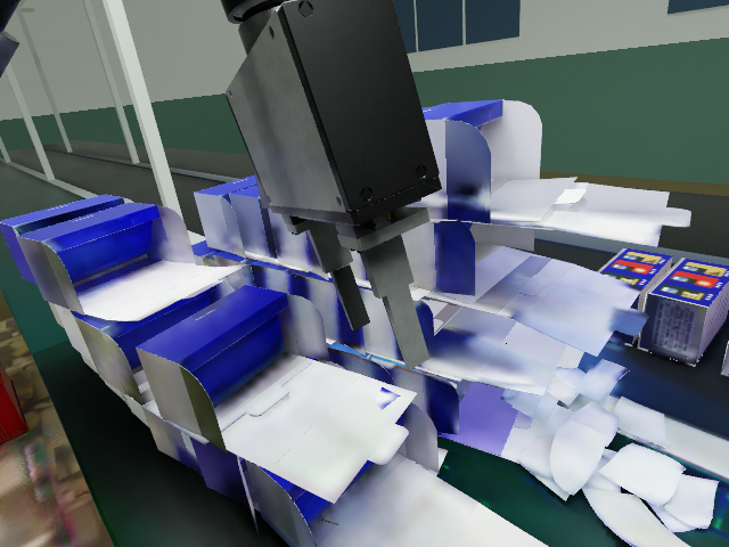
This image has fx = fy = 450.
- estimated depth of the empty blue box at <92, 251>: 48.3 cm
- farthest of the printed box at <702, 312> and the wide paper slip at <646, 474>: the printed box
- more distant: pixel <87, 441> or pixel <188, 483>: pixel <87, 441>
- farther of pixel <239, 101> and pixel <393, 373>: pixel <393, 373>
